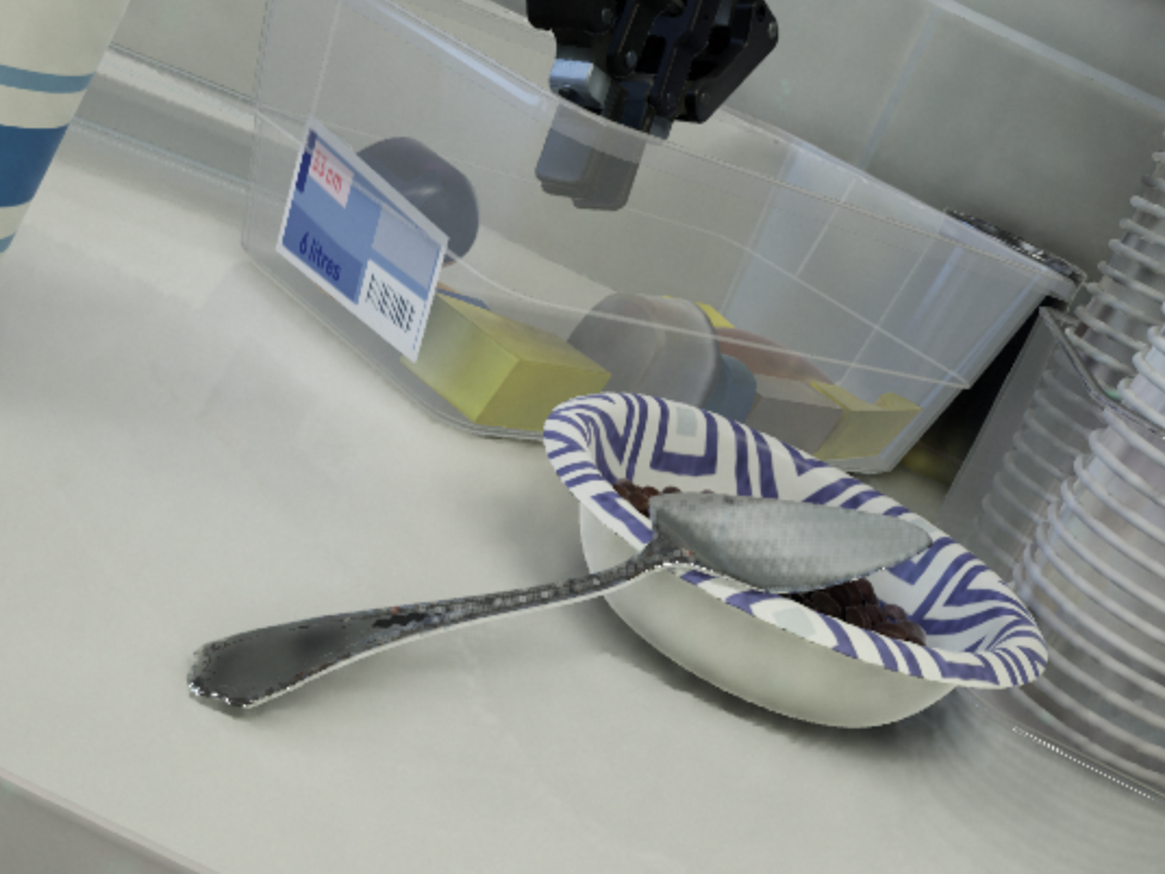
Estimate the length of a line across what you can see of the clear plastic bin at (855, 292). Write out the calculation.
Real span ≈ 31.1 cm
Edge pixels: (254, 133), (947, 406)
Apparent span = sqrt((947 - 254)^2 + (406 - 133)^2) = 745 px
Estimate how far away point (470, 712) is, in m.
0.332
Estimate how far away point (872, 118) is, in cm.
80.6
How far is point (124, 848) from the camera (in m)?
0.247
